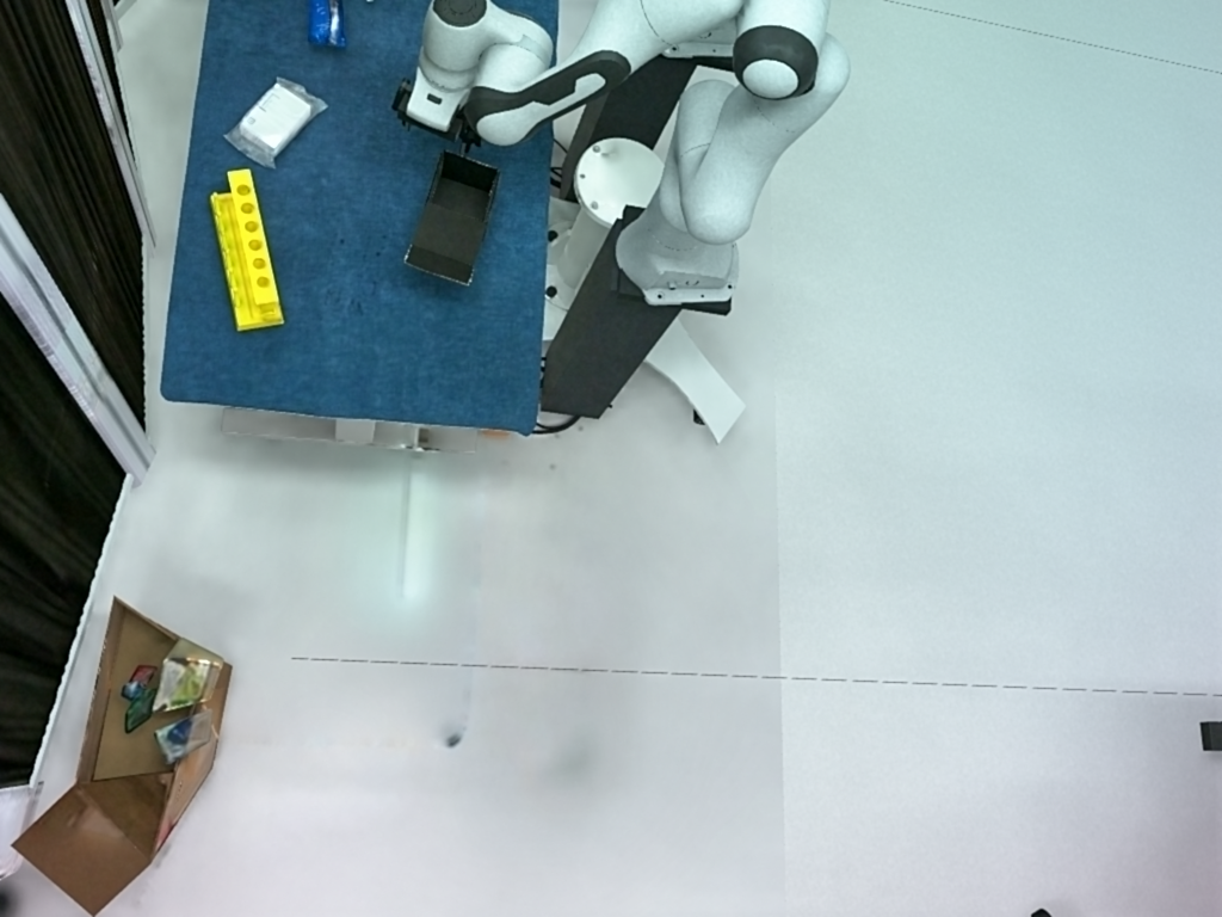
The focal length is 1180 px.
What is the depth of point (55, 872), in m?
2.06
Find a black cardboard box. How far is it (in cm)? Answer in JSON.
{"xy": [461, 183], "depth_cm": 204.8}
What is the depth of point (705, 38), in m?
2.20
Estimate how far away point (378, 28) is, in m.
2.09
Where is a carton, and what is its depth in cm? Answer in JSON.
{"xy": [142, 798], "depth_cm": 221.0}
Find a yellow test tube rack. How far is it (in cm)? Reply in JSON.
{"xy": [245, 237], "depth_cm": 184.5}
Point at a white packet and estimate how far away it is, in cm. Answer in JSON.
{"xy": [283, 110], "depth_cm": 197.5}
